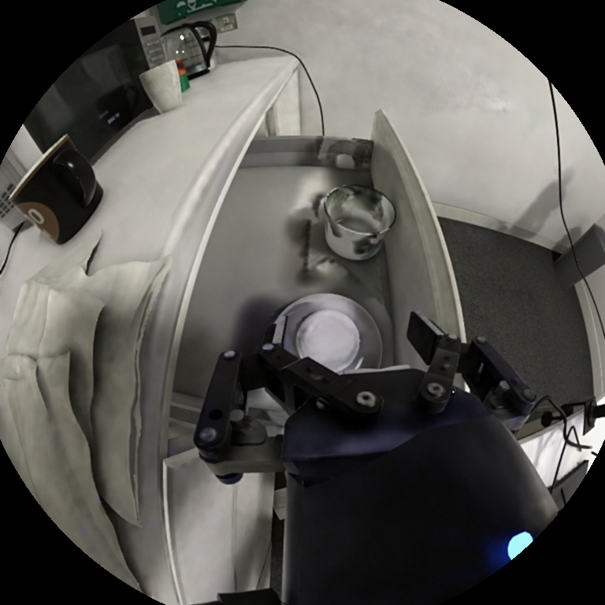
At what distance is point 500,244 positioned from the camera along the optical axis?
4.003 ft

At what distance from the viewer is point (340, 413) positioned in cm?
6.8

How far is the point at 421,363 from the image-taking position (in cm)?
21.2

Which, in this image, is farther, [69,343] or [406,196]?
[406,196]

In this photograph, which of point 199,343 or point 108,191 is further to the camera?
point 199,343

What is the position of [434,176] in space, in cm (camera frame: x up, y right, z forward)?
(73.4, 76.6, 103.2)

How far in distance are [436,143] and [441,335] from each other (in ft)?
4.156

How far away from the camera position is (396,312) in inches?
11.86

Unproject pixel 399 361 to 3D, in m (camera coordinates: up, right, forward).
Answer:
(-0.078, 0.127, 0.276)

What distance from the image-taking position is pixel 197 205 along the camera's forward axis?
160mm

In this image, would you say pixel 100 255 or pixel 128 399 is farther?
pixel 100 255

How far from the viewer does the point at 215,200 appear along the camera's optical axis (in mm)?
191

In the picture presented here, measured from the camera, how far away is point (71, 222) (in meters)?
0.135

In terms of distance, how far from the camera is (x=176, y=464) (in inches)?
5.44

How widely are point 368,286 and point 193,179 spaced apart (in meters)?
0.272

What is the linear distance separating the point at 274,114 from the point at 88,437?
1.929ft

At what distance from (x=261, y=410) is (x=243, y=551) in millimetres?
371
